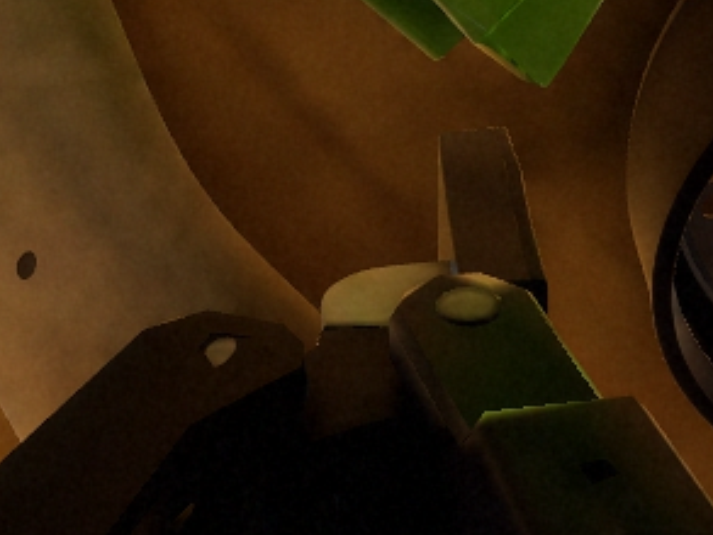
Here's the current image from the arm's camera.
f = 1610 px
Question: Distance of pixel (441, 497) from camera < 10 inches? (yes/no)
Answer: Yes.

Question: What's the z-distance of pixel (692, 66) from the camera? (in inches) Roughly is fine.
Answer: I'd estimate 6 inches.

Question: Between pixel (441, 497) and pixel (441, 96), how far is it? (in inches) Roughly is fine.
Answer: It's about 3 inches.

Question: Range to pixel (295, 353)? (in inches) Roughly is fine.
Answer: Close to 5 inches.

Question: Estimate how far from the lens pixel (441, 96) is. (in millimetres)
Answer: Pixel (441, 96) sits about 182 millimetres away.

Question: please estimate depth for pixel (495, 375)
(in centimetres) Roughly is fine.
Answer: 12 centimetres, roughly.

